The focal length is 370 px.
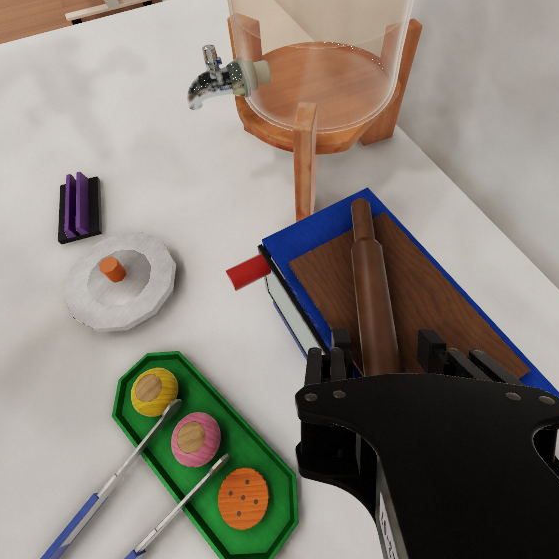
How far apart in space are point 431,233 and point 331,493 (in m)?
0.256

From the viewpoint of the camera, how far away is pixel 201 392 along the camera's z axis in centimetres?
32.1

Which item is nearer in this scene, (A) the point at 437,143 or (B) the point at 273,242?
(B) the point at 273,242

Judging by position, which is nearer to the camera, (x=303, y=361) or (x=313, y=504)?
(x=313, y=504)

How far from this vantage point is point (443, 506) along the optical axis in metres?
0.091

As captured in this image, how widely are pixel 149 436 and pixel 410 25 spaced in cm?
42.1

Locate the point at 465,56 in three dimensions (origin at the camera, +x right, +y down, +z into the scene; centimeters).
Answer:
(17.9, -21.6, 32.8)

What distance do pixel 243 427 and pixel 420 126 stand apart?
387 millimetres

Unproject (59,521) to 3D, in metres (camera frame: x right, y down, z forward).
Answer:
(-0.160, 0.173, 0.292)

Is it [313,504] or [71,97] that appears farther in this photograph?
[71,97]

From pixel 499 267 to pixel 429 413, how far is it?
0.296 m

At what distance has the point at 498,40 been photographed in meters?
0.291

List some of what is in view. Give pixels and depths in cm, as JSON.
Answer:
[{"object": "holder", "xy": [86, 202], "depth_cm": 41.3}, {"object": "case", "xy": [274, 248], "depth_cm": 24.8}, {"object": "lid", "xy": [120, 266], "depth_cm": 34.0}, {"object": "pink rounded toy food", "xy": [203, 437], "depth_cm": 27.9}, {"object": "yellow rounded toy food", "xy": [155, 397], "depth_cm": 29.4}, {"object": "pestle", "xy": [376, 341], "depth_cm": 19.4}]

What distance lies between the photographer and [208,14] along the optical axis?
612mm

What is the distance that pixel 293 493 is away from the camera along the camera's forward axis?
282 mm

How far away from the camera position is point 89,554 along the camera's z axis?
0.282m

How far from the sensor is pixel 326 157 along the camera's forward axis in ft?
1.439

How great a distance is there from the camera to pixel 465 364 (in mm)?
160
